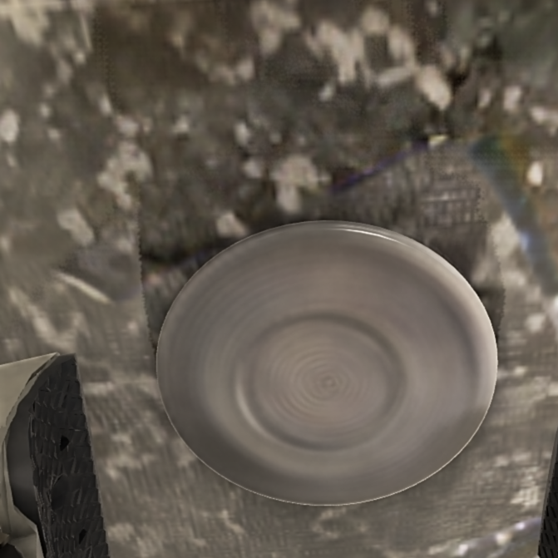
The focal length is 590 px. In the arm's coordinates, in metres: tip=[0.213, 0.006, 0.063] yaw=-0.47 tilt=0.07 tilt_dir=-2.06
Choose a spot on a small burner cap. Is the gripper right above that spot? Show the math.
Small burner cap: pixel (351, 374)
Spot straight below the gripper: (322, 391)
Gap right in the image ≈ 0.007 m
Gap up in the image ≈ 0.005 m
Image right, in the arm's axes = (cos(yaw), sin(yaw)) = (cos(-0.47), sin(-0.47)) = (0.892, -0.453)
Image up, in the arm's axes = (-sin(yaw), cos(yaw)) = (0.453, 0.892)
Move = gap right * image right + gap up * image up = 0.007 * (0.892, -0.453) + 0.005 * (0.453, 0.892) = (0.009, 0.001) m
Target = tip + move = (0.213, 0.006) + (0.009, 0.001) = (0.222, 0.007) m
Length of the move = sqrt(0.009^2 + 0.001^2) = 0.009 m
Lined up (within 0.02 m)? 0.009 < 0.02, so yes
